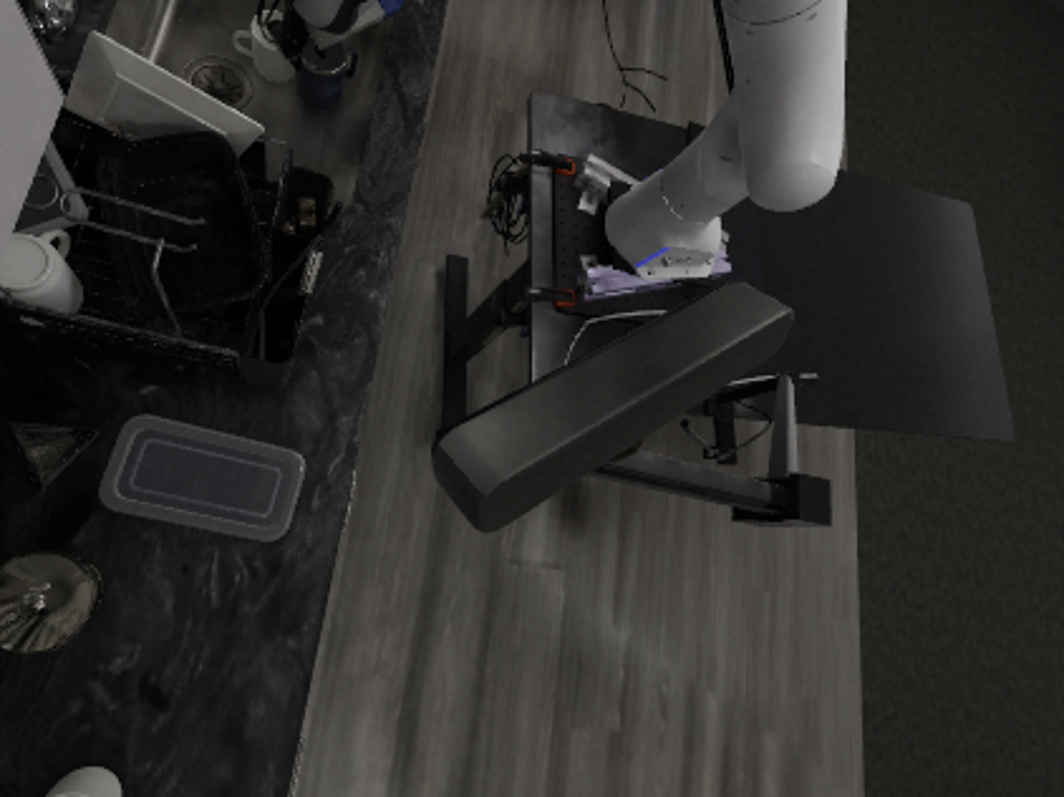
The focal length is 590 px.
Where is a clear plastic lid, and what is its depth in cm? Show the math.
Pixel: (248, 480)
Endpoints: (191, 526), (214, 430)
Size in pixels = √((214 - 191)² + (526 - 430)²) = 99 px
Actual size ≈ 12.5 cm
Depth = focal length · actual size / size in pixels = 590 · 12.5 / 99 = 74.5 cm
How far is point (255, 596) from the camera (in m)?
0.779
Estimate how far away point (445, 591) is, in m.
1.725
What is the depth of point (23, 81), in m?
0.344
